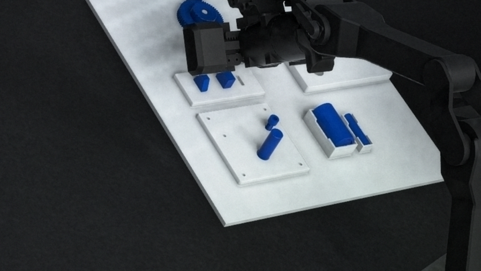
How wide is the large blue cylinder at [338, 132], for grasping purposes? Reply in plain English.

Measured across, the large blue cylinder at [338, 132] comes to 3cm.

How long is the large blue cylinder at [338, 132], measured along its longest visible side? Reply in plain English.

In real life, the large blue cylinder at [338, 132] is about 6cm long.

